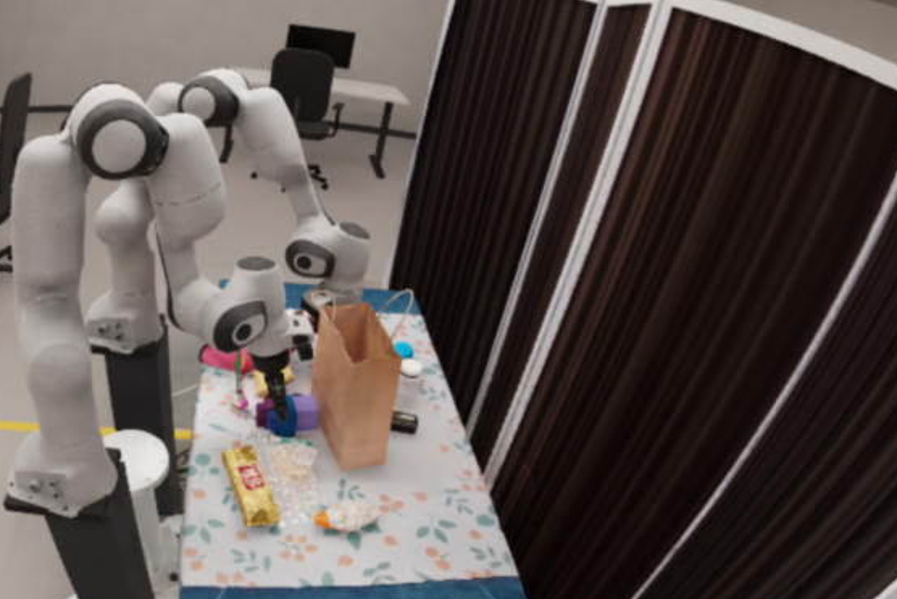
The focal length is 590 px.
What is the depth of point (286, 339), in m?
1.047
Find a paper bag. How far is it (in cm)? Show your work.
Position in the image: (355, 422)
Opposite edges: (362, 303), (362, 468)
Span in the image = 468 - 303 = 165 px
Physical span: about 34.1 cm
Distance = focal length * physical span / span in the image = 590 * 34.1 / 165 = 121.9 cm
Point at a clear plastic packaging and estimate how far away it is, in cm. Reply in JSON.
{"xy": [265, 436], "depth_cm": 114.3}
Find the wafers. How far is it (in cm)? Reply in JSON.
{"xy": [267, 511], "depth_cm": 98.8}
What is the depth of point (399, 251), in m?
2.094
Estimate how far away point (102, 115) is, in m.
0.567
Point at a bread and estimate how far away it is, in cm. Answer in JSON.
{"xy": [289, 465], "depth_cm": 108.0}
